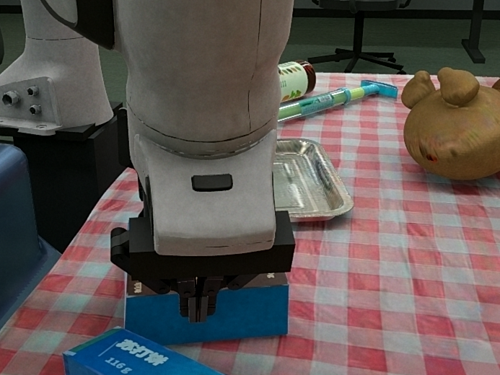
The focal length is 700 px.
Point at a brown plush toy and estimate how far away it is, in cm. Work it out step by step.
Location: (460, 130)
Edge pixels: (450, 67), (450, 178)
Size in the image = 178 - 67 = 111 px
Physical size: about 13.7 cm
Distance = focal length * physical size / size in the image = 700 * 13.7 / 111 = 86.4 cm
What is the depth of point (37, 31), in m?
1.060
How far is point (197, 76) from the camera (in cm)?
33.6
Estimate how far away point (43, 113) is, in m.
1.097
